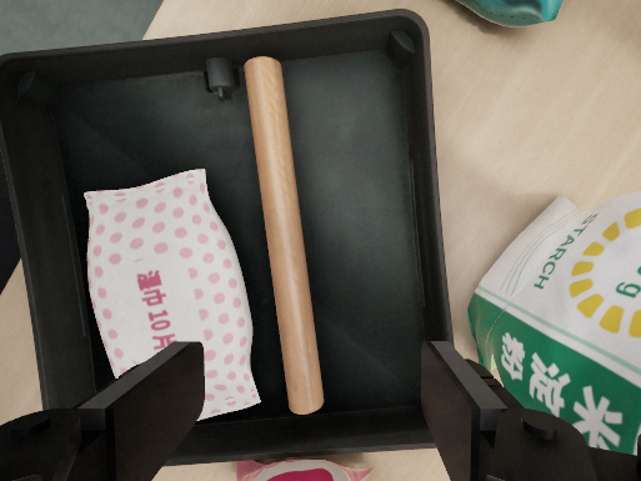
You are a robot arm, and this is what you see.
From the lens, the wooden rolling pin at pixel (269,156) is about 22 cm away.
Measured from the camera, pixel (582,28) is 22 cm away.
Looking through the camera, pixel (228,76) is about 23 cm away.
